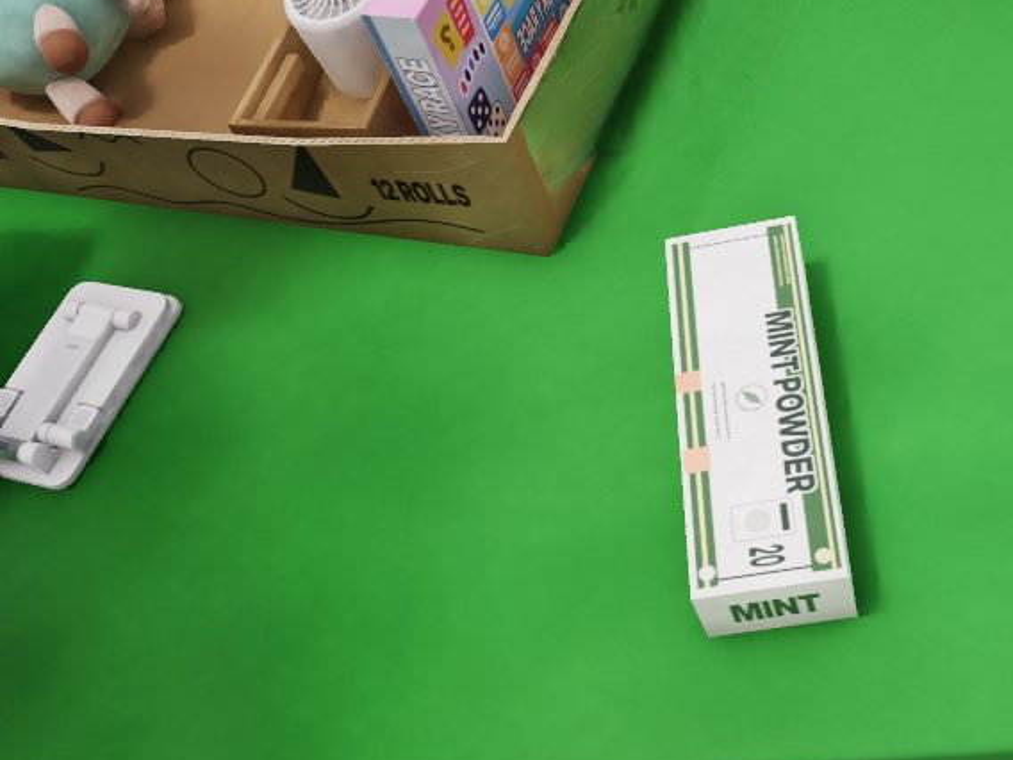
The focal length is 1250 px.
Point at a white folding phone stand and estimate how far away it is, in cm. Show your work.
Position in the image: (86, 380)
Endpoints: (10, 478), (129, 289)
Size in pixels = sqrt((129 - 10)^2 + (478 - 289)^2) = 223 px
Physical size: about 11.2 cm
Distance from the camera = focal length * physical size / size in pixels = 1250 * 11.2 / 223 = 62.8 cm
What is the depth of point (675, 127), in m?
0.656
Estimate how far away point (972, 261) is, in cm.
57.0
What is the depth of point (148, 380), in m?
0.633
